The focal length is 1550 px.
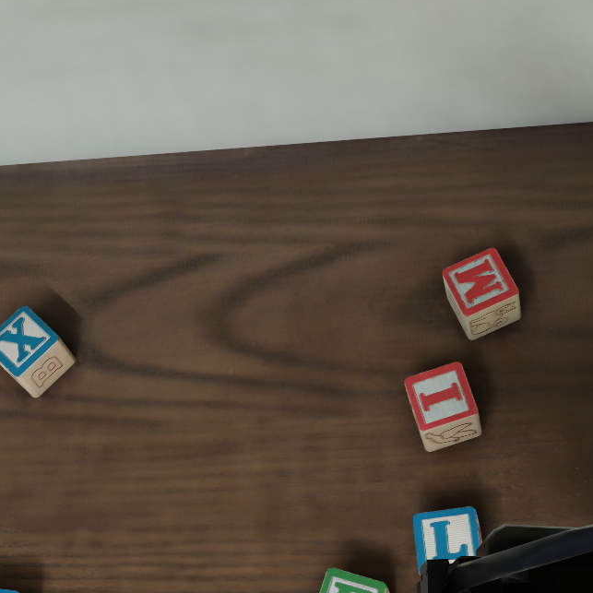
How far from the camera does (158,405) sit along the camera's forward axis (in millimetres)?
811

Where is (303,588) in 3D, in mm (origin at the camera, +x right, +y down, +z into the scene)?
(4, 142, 755)

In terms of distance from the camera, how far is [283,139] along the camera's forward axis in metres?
0.86

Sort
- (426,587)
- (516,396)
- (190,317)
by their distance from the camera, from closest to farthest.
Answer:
(426,587)
(516,396)
(190,317)

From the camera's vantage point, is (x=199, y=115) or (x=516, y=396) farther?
(x=199, y=115)

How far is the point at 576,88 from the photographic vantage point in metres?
0.81

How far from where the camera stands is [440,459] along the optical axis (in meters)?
0.77

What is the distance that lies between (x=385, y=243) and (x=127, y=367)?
5.98 inches

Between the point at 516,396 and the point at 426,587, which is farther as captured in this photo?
the point at 516,396

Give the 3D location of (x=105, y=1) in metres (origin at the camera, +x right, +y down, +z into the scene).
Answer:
(-0.092, -0.143, 0.749)

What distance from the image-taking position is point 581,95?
0.82 meters

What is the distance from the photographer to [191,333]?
82.6cm

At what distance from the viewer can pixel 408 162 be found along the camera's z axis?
84.8 cm

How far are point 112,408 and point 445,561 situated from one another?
1.556ft

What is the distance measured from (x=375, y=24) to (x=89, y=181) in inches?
8.13

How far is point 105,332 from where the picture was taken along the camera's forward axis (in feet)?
2.74

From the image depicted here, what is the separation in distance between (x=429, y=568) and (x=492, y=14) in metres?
0.45

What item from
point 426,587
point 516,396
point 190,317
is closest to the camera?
point 426,587

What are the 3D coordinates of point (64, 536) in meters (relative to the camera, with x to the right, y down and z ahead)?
(-0.117, 0.121, 0.789)

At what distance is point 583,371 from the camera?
2.553ft

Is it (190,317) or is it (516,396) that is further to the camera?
(190,317)

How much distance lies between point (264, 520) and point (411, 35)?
253 mm

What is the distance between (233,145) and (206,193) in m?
0.03
